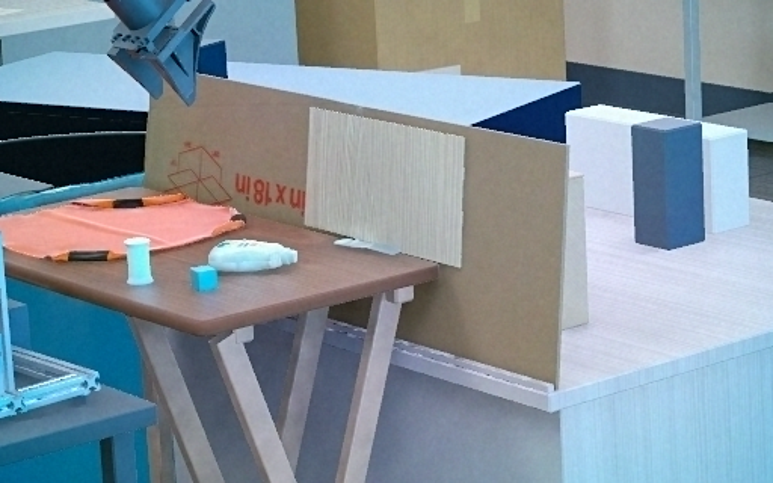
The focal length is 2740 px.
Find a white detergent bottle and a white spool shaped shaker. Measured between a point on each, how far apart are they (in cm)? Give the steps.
White detergent bottle: at (221, 255), depth ≈ 312.6 cm
White spool shaped shaker: at (133, 245), depth ≈ 309.4 cm
Gap across the image ≈ 9.8 cm
Depth gap = 312.6 − 309.4 = 3.2 cm
Total distance = √(gap across the image² + depth gap²) = √(9.8² + 3.2²) = 10.3 cm
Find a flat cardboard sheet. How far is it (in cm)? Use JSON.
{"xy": [521, 334], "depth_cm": 303.6}
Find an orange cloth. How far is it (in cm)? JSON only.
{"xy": [126, 221], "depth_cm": 341.2}
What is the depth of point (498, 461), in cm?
312.2
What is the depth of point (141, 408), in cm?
287.4
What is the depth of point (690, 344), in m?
3.148
